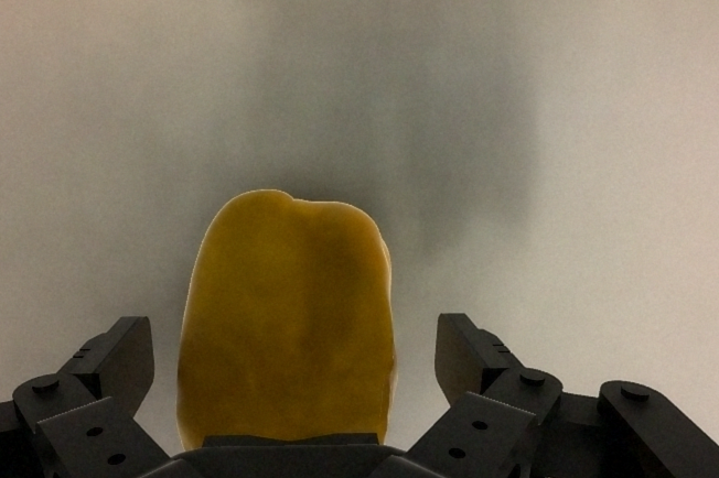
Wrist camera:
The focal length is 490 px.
### Lining up with the point at x=124, y=1 — what's the left/right and up/down move for the gripper?
A: right 2.2 inches, then up 4.0 inches
B: left 2.2 inches, then up 4.0 inches
C: right 2.2 inches, then down 4.0 inches
D: left 2.2 inches, then down 4.0 inches
B

### Determine whether the point at x=697, y=330 is within 20 inches of the end-effector fingertips.
A: No
B: Yes
B

### How should the jaws travel relative to themselves to get to the point at x=483, y=225?
A: right 2.8 inches, then up 1.0 inches, then forward 1.6 inches
B: right 2.8 inches, then down 1.0 inches, then forward 1.6 inches
C: left 2.8 inches, then up 1.0 inches, then forward 1.6 inches
D: left 2.8 inches, then down 1.0 inches, then forward 1.6 inches
A

### How far is the point at x=124, y=1 beyond where the jaws currently end, along the gripper axis?
A: 7.7 inches
B: 16.7 inches
C: 1.6 inches
D: 3.6 inches
C

